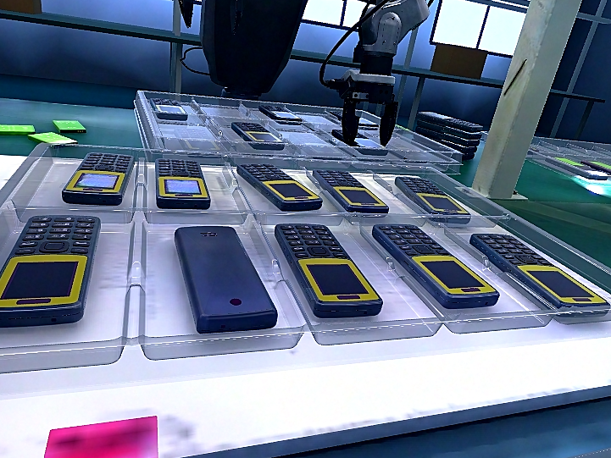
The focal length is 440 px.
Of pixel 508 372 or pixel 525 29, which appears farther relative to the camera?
pixel 525 29

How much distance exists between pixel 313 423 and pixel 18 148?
1.673 feet

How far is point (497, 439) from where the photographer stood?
233 mm

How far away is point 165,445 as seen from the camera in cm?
18.5

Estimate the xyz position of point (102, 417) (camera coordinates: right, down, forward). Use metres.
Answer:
(-0.088, 0.082, 0.192)

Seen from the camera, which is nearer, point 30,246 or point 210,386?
point 210,386

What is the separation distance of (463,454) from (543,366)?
0.297 feet

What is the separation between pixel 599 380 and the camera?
0.887 ft

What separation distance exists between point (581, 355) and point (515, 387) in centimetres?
7.4

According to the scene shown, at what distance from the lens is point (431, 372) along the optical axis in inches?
9.98

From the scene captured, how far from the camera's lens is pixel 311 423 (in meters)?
0.21

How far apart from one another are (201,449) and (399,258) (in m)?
0.23

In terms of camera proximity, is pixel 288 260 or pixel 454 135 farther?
pixel 454 135

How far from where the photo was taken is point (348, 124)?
2.261ft

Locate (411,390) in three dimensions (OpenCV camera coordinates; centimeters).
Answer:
(5.6, 8.6, 23.7)

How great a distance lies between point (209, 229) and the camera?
13.52 inches

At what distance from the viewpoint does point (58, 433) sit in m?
0.18
